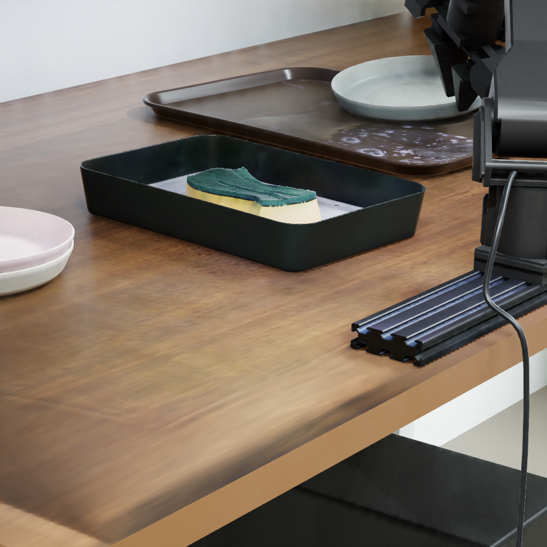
### What's the range from the camera to the point at (364,85)?
(1) 2.15 meters
(2) 4.39 meters
1

### How far into the scene is the cream-white plate at pixel (47,270), counting from the camera?
(1) 1.45 meters
(2) 0.35 meters
(3) 0.17 meters
(4) 0.71 meters
1

### Quick check: how far is the black rectangular tray at pixel (112,190) from the point at (411,477)?
(1) 0.10 meters
(2) 0.23 meters
(3) 1.10 meters
(4) 0.50 meters
4

